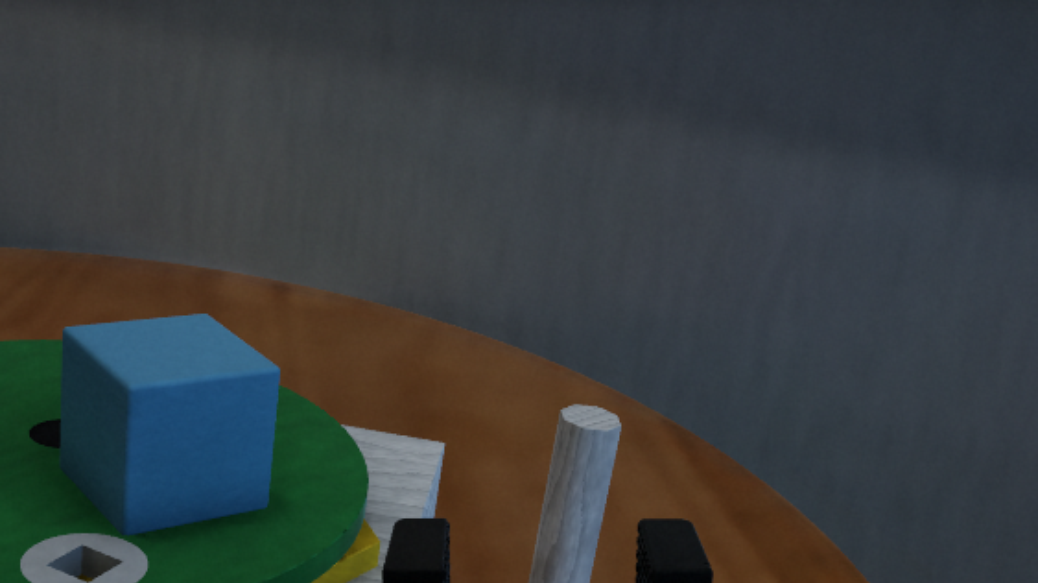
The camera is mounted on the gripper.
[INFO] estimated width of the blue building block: 41 mm
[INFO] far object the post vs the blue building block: the post
